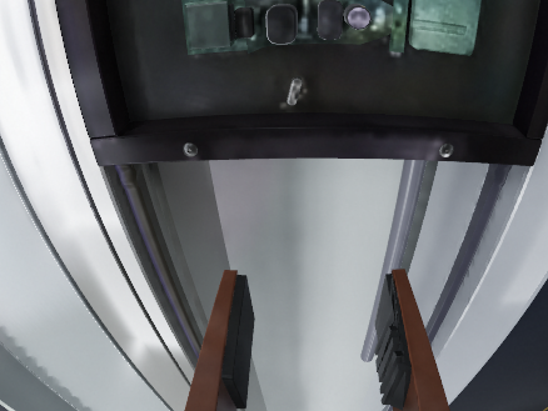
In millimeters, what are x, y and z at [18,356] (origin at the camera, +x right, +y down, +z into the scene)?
(-270, 150, 283)

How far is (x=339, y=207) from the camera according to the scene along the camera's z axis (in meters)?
0.29

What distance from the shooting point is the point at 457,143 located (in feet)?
0.36

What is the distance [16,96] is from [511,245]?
0.23 metres

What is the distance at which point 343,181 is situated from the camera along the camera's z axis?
0.898 ft

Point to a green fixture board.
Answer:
[219,1]

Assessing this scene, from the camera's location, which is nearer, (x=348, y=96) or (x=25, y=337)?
(x=348, y=96)

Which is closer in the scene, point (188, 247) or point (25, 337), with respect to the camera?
point (188, 247)

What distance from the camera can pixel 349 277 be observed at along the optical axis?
34.3cm

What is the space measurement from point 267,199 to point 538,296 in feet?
5.85

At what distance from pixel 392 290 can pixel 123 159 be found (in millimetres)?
104

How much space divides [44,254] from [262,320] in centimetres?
27.4

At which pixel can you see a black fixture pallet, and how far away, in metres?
(379,105), 0.118 metres

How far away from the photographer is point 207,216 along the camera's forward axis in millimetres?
264

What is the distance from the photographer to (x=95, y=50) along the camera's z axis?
9.9 centimetres

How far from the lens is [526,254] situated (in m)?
0.15

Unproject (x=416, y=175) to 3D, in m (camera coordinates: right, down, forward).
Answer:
(0.094, -0.021, 0.224)

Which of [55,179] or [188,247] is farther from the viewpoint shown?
[188,247]

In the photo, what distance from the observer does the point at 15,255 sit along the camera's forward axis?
178 mm
